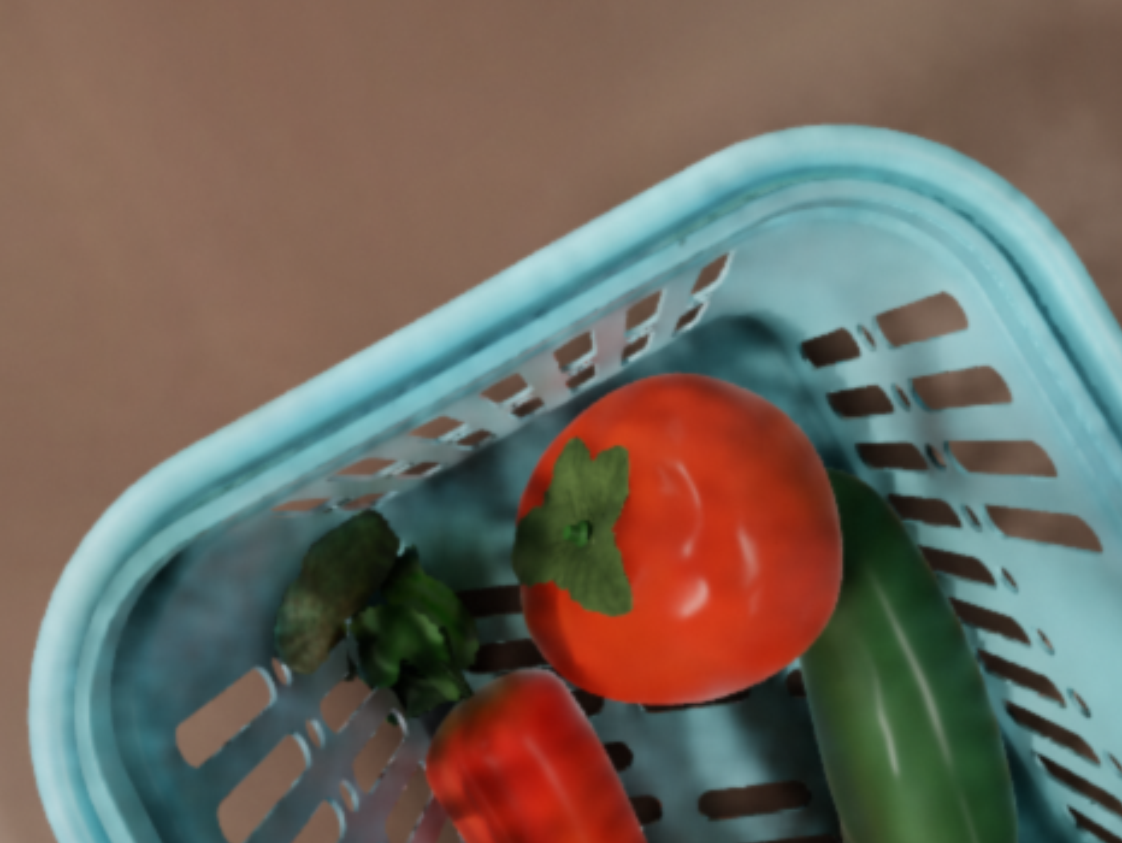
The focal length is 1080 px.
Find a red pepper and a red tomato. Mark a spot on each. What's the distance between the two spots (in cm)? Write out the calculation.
Red pepper: at (509, 764), depth ≈ 27.9 cm
Red tomato: at (706, 502), depth ≈ 24.5 cm
Difference in the image plane ≈ 8.7 cm
Depth difference = 27.9 − 24.5 = 3.4 cm
Straight-line distance = √(difference in the image plane² + depth difference²) = √(8.7² + 3.4²) = 9.3 cm
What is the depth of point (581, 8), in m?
0.34
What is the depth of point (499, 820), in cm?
28.2
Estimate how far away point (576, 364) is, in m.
0.25
